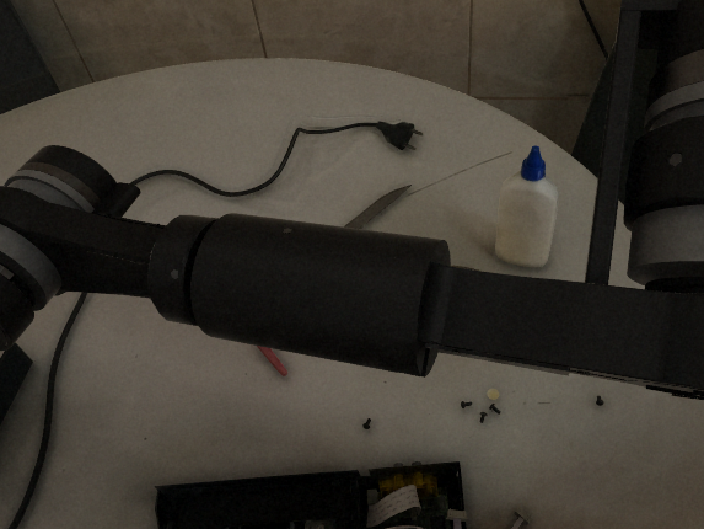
Taking depth into account, the white glue bottle located at x=536, y=208 and the black handled knife located at x=356, y=222 are 204 mm apart.
The camera sees the black handled knife located at x=356, y=222 at a depth of 690 mm.
In camera coordinates, the white glue bottle located at x=536, y=208 has a depth of 561 mm.
Of pixel x=495, y=337 and pixel x=331, y=512, the one in front from the camera's view is pixel x=495, y=337.
Measured from the camera, pixel x=26, y=461 is 565 mm away.
Pixel x=311, y=167 appears at a camera distance of 763 mm.
